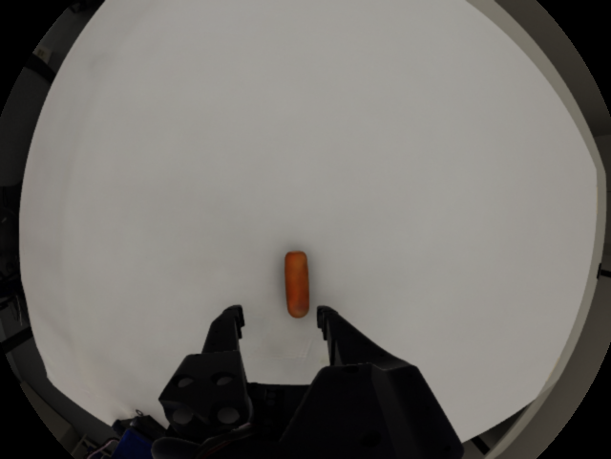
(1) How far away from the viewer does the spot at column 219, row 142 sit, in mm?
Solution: 137 millimeters
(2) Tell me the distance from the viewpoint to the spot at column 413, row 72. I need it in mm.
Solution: 148 millimeters
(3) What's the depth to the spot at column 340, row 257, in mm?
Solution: 153 millimeters
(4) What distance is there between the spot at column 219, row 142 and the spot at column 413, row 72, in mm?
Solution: 174 millimeters
